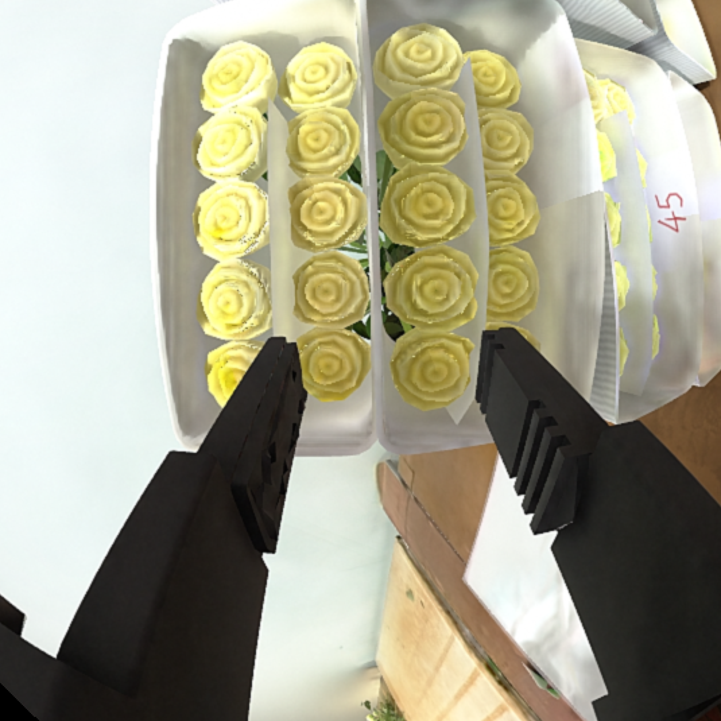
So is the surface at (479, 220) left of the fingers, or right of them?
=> right
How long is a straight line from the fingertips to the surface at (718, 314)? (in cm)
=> 26.4 cm
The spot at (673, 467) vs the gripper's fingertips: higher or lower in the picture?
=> lower
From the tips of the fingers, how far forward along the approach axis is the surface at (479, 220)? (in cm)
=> 8.6 cm
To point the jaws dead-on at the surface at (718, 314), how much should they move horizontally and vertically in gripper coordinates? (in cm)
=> 24.2 cm to the right and 3.4 cm down
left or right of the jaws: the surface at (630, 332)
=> right
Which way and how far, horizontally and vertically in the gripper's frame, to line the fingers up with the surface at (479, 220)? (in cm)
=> 4.2 cm to the right and 1.9 cm up
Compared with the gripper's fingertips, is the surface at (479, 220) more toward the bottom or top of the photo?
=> top
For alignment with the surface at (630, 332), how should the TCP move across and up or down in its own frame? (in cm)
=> 13.6 cm to the right and 3.6 cm down
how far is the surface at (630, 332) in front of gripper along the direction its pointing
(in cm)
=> 8.4 cm
